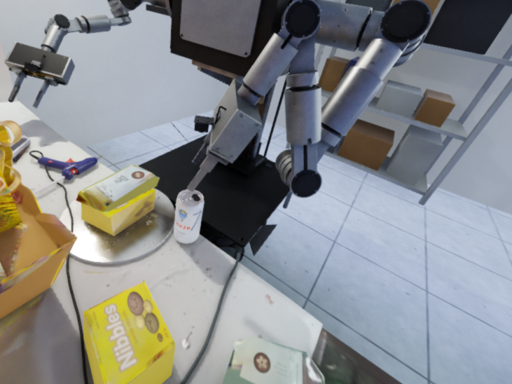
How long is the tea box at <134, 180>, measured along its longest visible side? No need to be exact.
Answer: 6 inches.
